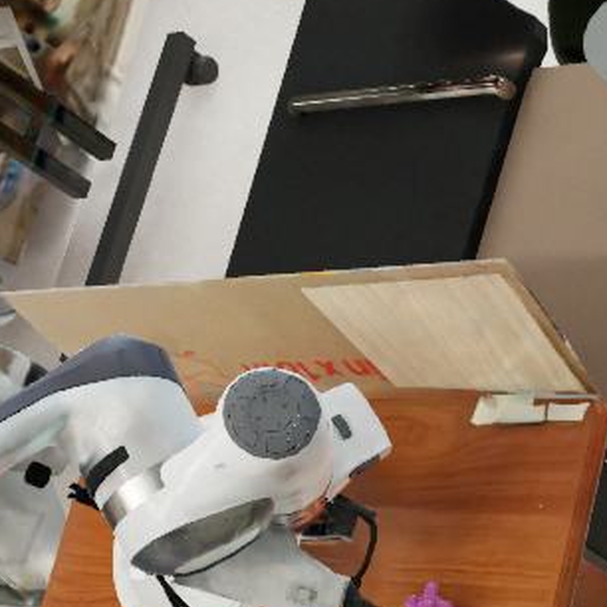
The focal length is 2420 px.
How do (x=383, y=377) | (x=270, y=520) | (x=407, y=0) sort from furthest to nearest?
(x=407, y=0), (x=383, y=377), (x=270, y=520)

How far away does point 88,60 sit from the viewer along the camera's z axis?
12.533 ft

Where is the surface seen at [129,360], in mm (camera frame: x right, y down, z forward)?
(-125, 41, 1754)

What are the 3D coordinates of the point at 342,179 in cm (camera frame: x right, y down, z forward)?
(3.9, -12.5, 244.7)

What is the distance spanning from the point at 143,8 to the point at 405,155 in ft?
5.016

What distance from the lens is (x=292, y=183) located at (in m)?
2.492

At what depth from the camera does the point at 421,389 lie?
6.947ft

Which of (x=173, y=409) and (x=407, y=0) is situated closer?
(x=173, y=409)

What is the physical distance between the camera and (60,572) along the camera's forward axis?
2303 mm

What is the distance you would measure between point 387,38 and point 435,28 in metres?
0.062

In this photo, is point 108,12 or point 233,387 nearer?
point 233,387

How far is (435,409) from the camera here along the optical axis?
2.082 meters

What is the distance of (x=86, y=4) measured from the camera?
3.854m

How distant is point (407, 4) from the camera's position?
2.499 meters

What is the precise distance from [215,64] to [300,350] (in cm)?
158.0

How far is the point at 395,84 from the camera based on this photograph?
2.458m

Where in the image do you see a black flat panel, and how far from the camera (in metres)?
(413, 22), 2.481 metres

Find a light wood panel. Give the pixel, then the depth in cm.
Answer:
[403,340], 204.3 cm

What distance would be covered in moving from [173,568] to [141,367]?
0.480 feet
